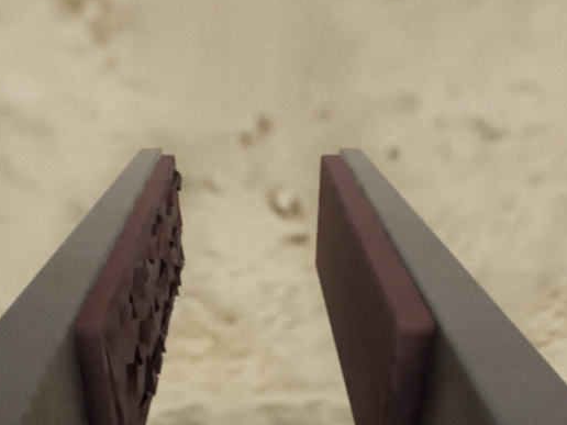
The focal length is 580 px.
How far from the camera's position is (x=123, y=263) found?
0.178 ft

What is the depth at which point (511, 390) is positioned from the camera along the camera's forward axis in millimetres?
36

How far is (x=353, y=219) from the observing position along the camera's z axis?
0.219ft

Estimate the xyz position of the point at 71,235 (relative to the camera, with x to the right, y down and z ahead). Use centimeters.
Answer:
(-2.2, 0.3, 5.9)

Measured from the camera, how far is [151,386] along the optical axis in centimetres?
6.1

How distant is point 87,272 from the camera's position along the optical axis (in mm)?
51

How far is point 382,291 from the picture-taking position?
0.050 meters

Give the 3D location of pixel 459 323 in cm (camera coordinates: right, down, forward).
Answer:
(1.3, 0.9, 4.4)

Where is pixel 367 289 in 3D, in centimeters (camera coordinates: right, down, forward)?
(0.8, 0.8, 5.6)

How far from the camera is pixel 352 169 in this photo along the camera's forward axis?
0.278ft

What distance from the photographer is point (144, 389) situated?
0.060 m

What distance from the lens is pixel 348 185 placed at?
3.12 inches
